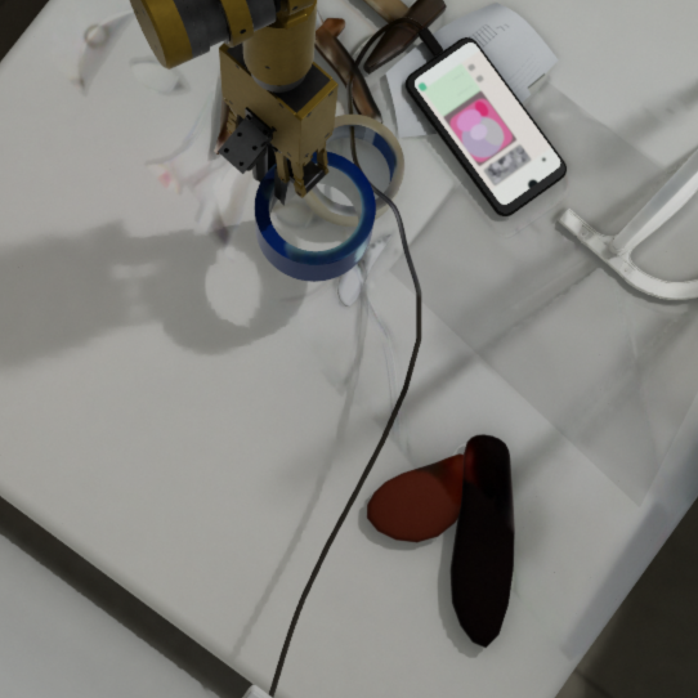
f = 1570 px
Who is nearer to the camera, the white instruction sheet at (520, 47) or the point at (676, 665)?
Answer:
the white instruction sheet at (520, 47)
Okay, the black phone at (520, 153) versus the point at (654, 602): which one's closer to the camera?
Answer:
the black phone at (520, 153)
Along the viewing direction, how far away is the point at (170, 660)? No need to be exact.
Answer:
approximately 146 cm
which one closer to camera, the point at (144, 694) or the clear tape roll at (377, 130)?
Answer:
the point at (144, 694)
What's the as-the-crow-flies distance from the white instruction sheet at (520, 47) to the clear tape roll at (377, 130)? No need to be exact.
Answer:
approximately 17 cm
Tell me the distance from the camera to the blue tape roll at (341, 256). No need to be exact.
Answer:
approximately 132 cm
